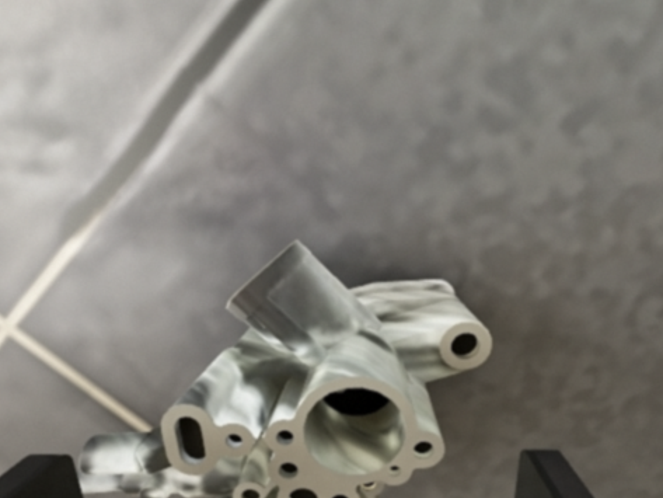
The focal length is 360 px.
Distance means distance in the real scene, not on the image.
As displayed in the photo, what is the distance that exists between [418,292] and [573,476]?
0.08m

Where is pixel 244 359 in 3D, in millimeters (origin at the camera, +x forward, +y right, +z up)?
(102, -24, -35)

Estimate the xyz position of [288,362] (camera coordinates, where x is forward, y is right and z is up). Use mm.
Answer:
(99, -12, -35)

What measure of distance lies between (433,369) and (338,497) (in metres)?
0.04

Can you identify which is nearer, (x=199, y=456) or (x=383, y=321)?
(x=199, y=456)

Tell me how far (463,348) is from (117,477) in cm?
11.9

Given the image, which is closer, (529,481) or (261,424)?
(529,481)

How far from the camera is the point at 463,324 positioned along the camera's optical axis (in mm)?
98

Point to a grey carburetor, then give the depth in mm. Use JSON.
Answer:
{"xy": [337, 373], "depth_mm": 78}

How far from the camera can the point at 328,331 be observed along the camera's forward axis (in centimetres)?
9.7

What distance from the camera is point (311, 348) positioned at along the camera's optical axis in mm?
90

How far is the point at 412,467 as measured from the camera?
7.6 cm

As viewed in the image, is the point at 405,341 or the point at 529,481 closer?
the point at 529,481

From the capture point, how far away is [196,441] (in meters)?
0.08

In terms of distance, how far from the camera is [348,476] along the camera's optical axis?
0.255 ft

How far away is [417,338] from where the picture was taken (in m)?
0.10

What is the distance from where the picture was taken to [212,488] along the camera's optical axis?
0.11 metres
